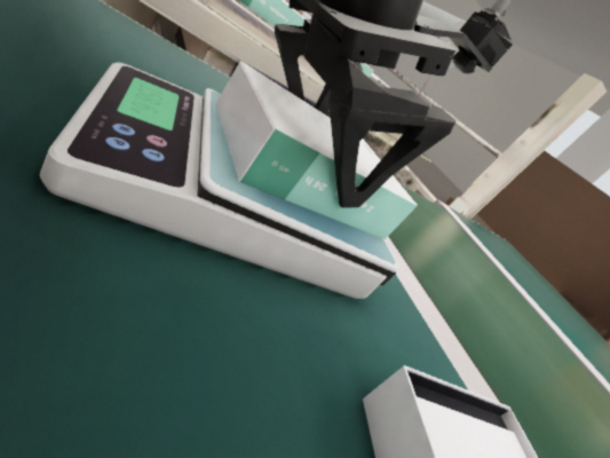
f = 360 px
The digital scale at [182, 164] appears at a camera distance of 20 cm.
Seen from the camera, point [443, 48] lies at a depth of 18 cm.
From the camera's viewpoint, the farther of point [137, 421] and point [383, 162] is point [383, 162].
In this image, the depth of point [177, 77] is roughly 38 cm.
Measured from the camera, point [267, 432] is 15 cm away.
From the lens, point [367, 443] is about 17 cm away.
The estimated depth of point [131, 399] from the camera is 13 cm.
